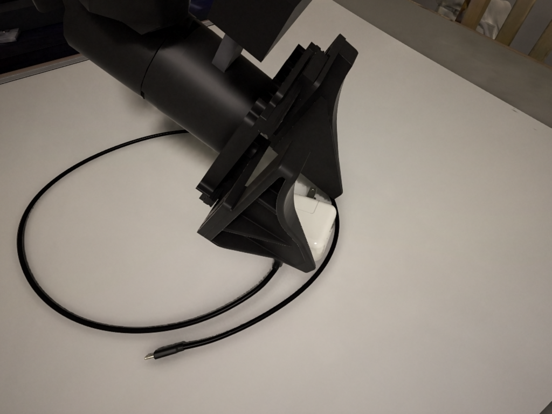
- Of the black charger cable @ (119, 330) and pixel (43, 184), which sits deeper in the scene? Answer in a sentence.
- Pixel (43, 184) is farther.
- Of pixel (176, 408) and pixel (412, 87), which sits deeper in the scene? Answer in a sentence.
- Pixel (412, 87) is farther.
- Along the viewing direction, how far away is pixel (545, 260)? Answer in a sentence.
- Pixel (545, 260) sits about 278 millimeters away.
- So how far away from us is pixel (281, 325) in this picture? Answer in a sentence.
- That's 247 millimeters.
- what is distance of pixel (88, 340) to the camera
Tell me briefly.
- Roughly 242 millimeters from the viewpoint.
